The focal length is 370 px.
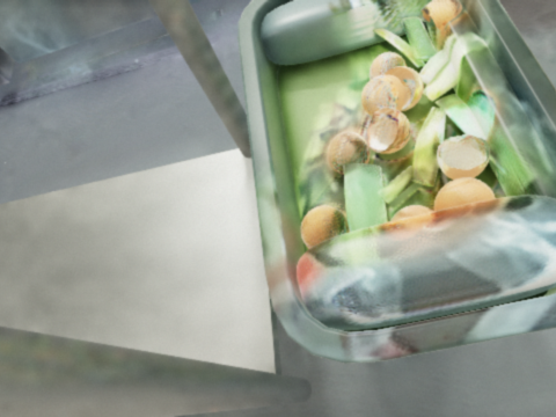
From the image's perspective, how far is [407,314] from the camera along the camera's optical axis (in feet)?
0.806

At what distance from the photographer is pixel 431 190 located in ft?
1.067

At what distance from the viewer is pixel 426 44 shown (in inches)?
14.49

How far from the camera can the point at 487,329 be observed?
214 mm

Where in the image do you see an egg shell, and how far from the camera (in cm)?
(465, 154), 31.8 cm

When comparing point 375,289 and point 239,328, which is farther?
point 239,328

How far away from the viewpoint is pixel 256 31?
399 mm

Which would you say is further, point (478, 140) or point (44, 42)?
point (44, 42)

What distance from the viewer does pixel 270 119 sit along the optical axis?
0.351 metres

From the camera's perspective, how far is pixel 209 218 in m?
0.613

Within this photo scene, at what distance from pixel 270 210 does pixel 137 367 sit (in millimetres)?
138

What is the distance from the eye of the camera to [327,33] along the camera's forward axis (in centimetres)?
39.4

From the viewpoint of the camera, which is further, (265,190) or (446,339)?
(265,190)

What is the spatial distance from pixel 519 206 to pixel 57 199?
74.6 cm

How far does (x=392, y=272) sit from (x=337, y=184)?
12.7cm

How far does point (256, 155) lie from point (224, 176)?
0.335m

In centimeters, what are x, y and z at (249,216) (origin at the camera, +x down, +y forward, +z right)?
(1.2, 59.5, -4.4)

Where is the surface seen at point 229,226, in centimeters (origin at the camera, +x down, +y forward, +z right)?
(2.8, 59.6, -7.5)
